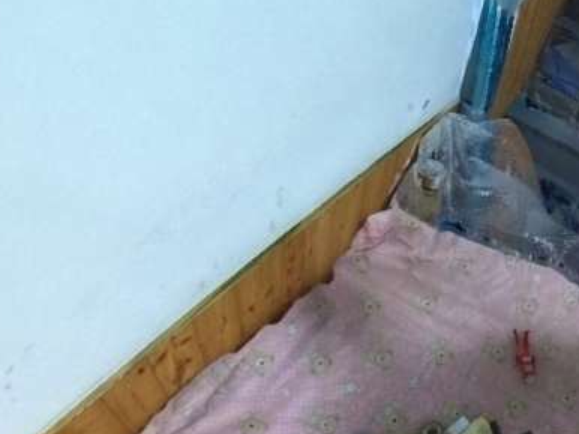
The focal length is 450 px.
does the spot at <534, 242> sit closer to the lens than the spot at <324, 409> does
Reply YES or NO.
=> NO
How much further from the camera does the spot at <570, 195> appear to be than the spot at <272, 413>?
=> Approximately 362 millimetres
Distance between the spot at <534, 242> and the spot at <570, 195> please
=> Approximately 221 millimetres
